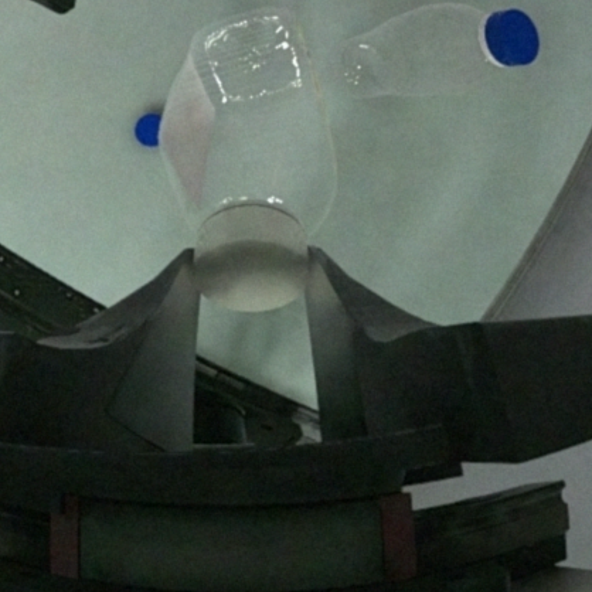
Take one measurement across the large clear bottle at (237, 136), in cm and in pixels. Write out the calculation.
True size ≈ 7.3 cm
Endpoints: (161, 155), (327, 114)
Apparent size = √((327 - 161)² + (155 - 114)²) = 171 px
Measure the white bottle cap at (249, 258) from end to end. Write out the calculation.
True size ≈ 3.9 cm
Endpoints: (194, 258), (308, 258)
Apparent size = 308 - 194 = 114 px
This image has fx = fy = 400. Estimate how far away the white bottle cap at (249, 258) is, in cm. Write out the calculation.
Distance from the camera = focal length × true size / apparent size = 400 × 3.9 / 114 = 13.7 cm
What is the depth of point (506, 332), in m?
0.031
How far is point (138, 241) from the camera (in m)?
0.365
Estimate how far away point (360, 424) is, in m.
0.078
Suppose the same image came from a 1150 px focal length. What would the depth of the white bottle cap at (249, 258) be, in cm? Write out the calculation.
Distance from the camera = focal length × true size / apparent size = 1150 × 3.9 / 114 = 39.3 cm
